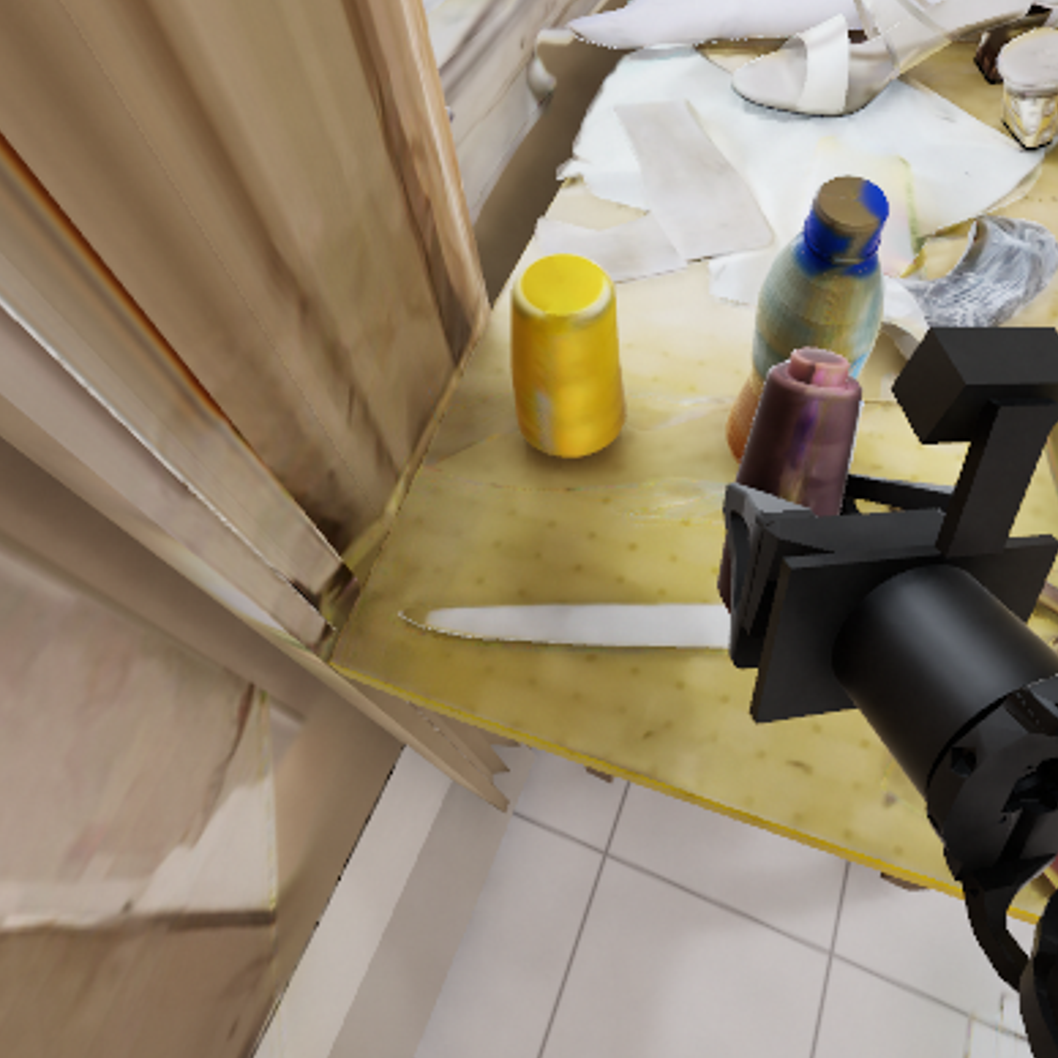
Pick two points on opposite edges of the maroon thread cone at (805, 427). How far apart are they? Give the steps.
True size ≈ 4.1 cm
Edge pixels: (755, 412), (853, 442)
Size in the image = √((853 − 755)² + (442 − 412)²) = 102 px
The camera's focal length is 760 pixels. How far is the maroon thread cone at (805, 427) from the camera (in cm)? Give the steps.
Depth = focal length × true size / size in the image = 760 × 4.1 / 102 = 30.5 cm
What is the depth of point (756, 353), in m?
0.398
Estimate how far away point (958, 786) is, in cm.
19.3
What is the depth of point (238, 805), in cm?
46.6
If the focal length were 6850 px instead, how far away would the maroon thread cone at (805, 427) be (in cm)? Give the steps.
Depth = focal length × true size / size in the image = 6850 × 4.1 / 102 = 275.3 cm
